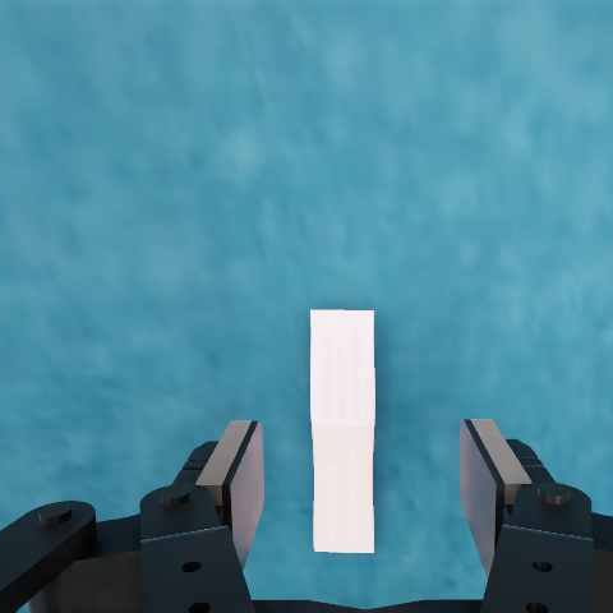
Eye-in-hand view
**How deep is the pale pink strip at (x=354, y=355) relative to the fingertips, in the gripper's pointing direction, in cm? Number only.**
3.1

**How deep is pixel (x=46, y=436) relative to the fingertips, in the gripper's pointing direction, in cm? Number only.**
3.6

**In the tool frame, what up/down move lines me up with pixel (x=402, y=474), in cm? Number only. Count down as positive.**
2.0

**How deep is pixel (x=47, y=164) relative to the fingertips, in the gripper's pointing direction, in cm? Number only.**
3.1

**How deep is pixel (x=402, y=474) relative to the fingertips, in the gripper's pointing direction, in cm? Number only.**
3.8

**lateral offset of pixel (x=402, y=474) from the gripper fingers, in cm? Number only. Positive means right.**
1.3

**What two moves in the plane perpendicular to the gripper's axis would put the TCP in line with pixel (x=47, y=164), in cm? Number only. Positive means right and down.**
(-8.2, -7.0)

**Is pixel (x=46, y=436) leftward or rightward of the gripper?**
left

